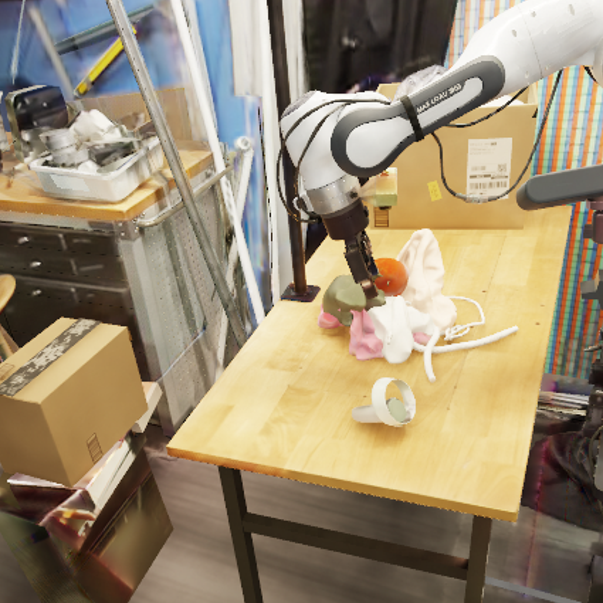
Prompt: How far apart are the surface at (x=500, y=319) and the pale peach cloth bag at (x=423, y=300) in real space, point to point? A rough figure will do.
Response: 0.2 meters

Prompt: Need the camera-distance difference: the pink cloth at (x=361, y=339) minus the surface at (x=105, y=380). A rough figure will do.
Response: -0.3 meters

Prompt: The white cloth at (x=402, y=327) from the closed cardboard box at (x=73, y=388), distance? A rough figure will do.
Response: 0.8 meters

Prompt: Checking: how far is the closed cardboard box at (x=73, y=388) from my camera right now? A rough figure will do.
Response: 1.6 meters

